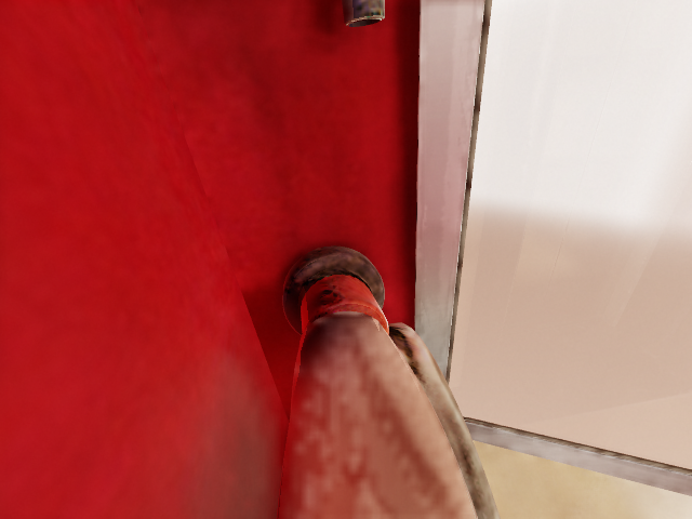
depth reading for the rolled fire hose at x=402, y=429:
6.2 in
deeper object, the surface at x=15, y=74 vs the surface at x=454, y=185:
the surface at x=454, y=185
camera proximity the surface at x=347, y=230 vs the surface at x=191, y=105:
the surface at x=191, y=105
